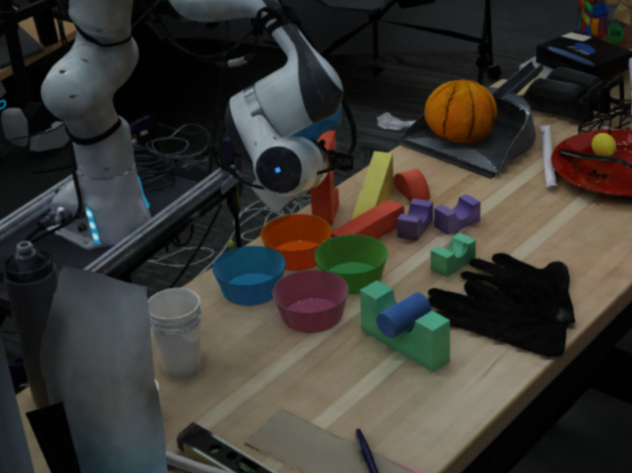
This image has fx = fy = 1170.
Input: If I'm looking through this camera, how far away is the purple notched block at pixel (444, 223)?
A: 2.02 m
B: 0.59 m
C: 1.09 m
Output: A
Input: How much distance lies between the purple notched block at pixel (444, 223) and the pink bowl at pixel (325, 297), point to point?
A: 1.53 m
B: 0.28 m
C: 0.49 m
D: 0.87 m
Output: B
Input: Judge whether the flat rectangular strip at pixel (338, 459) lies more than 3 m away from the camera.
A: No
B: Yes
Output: A
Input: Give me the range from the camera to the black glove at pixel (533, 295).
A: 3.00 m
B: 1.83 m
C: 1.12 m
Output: B
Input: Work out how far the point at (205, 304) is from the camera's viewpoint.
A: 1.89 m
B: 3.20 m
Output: A
